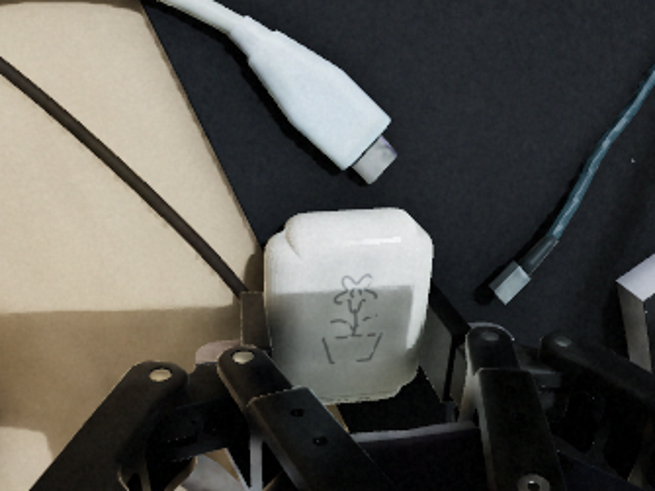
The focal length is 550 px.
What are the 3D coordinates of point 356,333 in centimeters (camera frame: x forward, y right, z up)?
(14.9, 0.8, -2.4)

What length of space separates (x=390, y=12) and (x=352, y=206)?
57 mm

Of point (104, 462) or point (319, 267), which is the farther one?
point (319, 267)

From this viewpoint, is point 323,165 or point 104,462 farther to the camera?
point 323,165

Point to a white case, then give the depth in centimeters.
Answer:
(372,310), 14.7 centimeters

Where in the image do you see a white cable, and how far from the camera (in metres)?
(313, 79), 0.139 metres

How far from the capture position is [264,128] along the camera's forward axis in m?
0.149

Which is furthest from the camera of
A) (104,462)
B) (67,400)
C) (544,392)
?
(67,400)

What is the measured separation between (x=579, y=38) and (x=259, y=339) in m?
0.134

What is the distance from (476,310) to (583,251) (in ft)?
0.147

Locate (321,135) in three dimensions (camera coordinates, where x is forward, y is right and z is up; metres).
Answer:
(0.144, -0.001, 0.029)

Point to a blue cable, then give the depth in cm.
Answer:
(509, 280), 16.6 cm

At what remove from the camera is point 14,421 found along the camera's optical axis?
172 mm

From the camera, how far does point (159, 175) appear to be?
15.2cm

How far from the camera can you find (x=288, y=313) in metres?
0.144

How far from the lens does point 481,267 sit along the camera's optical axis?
0.175 meters

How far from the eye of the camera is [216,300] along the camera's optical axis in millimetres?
168

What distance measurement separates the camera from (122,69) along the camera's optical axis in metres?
0.140

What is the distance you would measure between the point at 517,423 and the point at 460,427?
0.014m

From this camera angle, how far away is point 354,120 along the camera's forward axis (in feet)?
0.473
